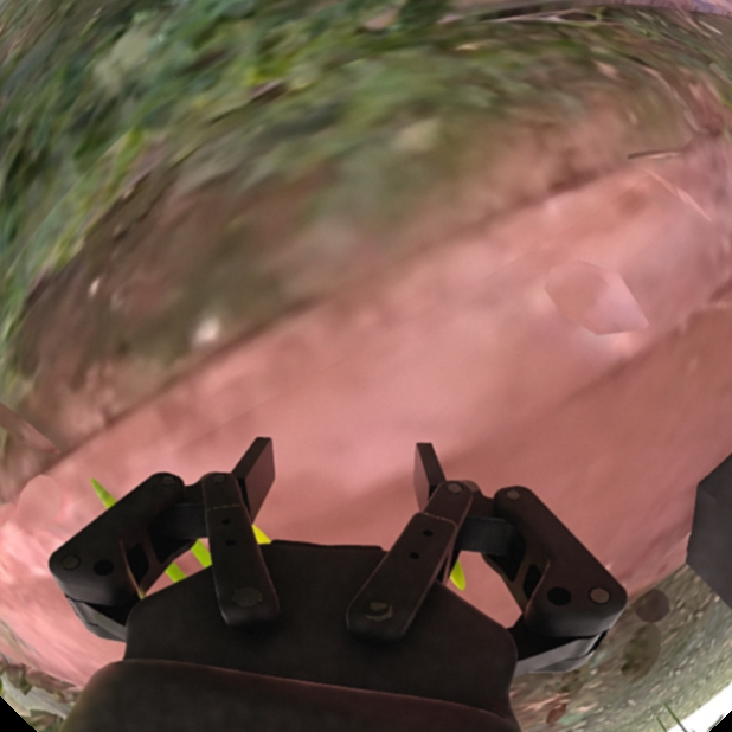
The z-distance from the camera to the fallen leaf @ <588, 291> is 189 millimeters.
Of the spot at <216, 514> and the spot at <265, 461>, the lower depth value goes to the spot at <216, 514>.
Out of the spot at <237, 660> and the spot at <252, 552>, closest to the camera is the spot at <237, 660>.
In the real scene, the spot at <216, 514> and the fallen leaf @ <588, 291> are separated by 226 millimeters, point to point.
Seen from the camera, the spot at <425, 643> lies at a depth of 53 millimeters.
